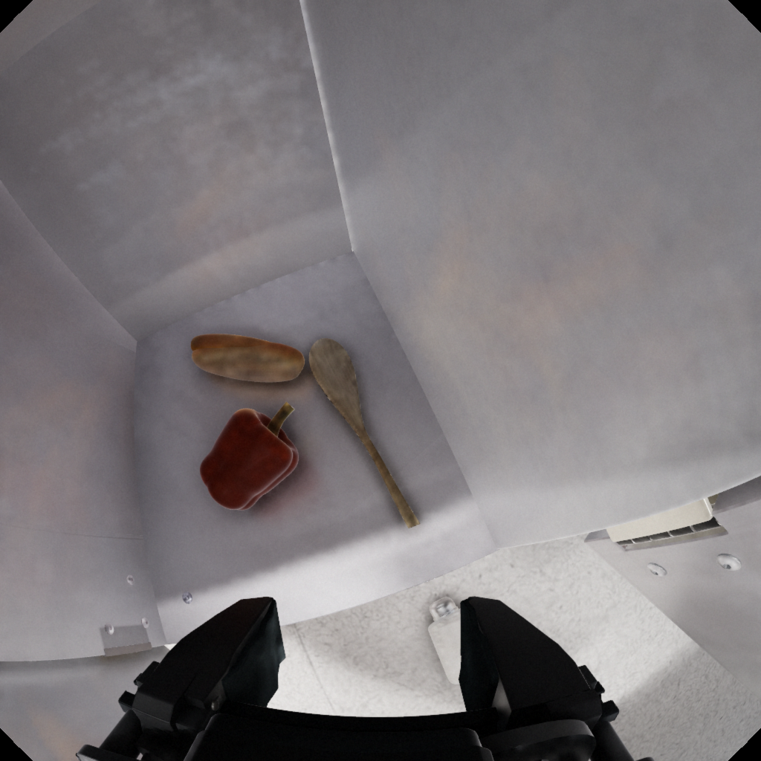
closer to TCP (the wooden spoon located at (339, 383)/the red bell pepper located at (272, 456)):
red bell pepper
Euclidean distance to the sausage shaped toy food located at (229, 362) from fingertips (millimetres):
205
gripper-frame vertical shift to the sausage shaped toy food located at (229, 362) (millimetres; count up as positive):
85
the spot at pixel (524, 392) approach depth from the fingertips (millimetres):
12
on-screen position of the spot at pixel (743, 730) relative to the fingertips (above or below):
below
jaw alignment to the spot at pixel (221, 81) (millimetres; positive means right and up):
[-96, 259]
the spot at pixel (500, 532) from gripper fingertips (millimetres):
109
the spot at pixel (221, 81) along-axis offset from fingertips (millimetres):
64
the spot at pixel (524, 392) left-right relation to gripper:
right
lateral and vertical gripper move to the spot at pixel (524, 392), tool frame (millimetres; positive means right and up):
[45, 67]
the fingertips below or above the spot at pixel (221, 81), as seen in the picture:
below
